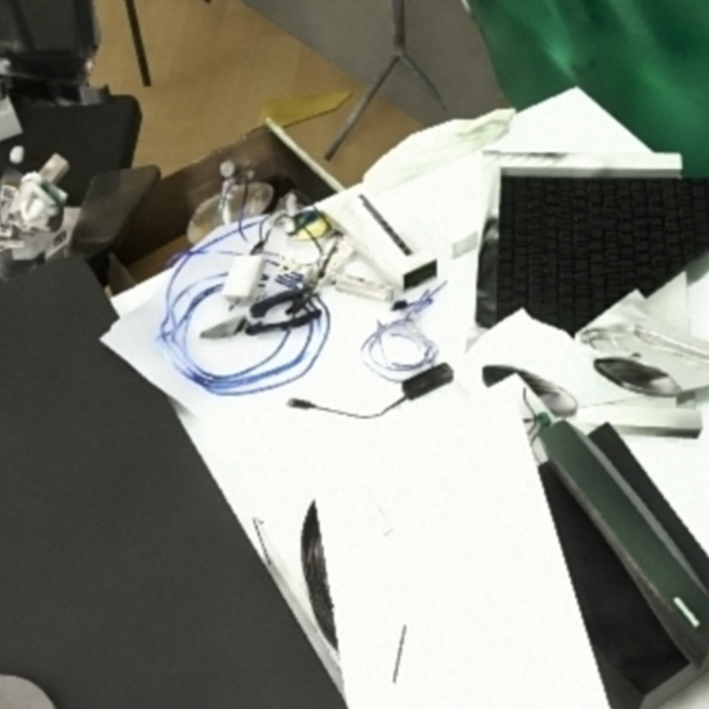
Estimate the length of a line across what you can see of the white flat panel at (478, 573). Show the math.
Real size ≈ 20.9 cm
Edges: (336, 608), (562, 554)
Size in pixels = √((562 - 336)² + (608 - 554)²) = 232 px
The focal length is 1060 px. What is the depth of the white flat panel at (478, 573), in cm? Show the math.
Depth = focal length × real size / size in pixels = 1060 × 20.9 / 232 = 95.5 cm
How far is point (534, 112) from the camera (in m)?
1.627
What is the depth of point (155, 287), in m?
1.475
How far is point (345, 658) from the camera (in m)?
0.940
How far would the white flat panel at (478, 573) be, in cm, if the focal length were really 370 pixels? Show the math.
Depth = focal length × real size / size in pixels = 370 × 20.9 / 232 = 33.3 cm
